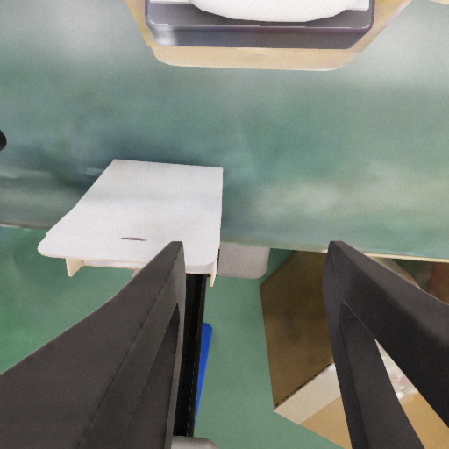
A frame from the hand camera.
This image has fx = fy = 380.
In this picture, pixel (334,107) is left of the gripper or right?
right

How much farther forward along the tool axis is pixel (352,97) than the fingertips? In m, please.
0.265 m

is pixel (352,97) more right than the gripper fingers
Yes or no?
yes

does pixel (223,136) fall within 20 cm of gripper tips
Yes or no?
no

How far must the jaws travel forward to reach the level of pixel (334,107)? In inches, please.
10.4 in

